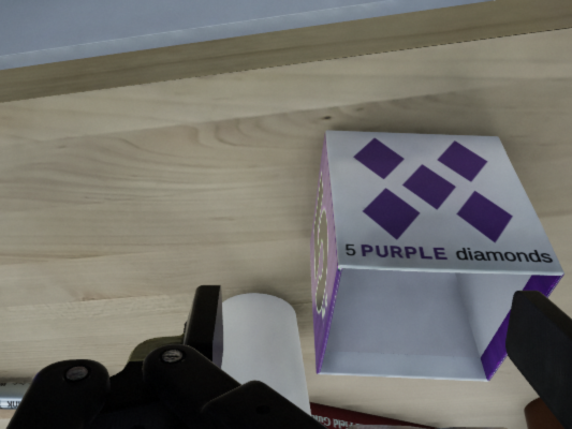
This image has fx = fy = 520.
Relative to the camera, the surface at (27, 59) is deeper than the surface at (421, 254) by 0.082 m.
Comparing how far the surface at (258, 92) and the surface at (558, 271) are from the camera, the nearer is the surface at (558, 271).
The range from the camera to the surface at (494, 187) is 0.217 m.
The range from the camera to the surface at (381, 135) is 0.239 m.
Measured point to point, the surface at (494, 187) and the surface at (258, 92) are 0.107 m apart.
